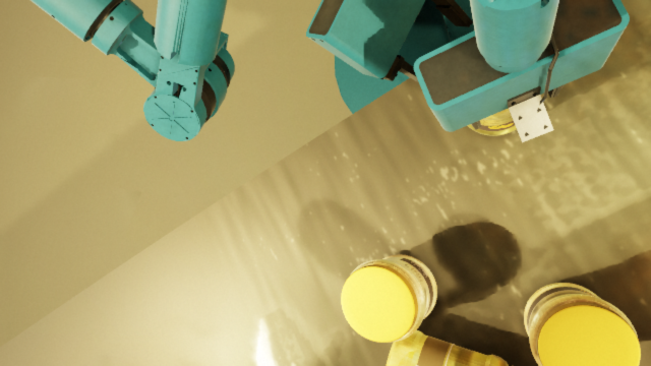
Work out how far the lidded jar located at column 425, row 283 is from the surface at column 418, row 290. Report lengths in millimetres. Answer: 59 mm
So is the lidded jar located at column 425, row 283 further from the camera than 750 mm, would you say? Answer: no
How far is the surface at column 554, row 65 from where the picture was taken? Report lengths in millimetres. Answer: 325 mm
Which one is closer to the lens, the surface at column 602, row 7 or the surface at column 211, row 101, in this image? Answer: the surface at column 602, row 7
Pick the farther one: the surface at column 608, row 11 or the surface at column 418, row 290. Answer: the surface at column 418, row 290
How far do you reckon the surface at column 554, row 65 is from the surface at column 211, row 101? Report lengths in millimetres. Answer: 410 mm
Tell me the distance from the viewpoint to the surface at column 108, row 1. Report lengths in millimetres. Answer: 527 mm
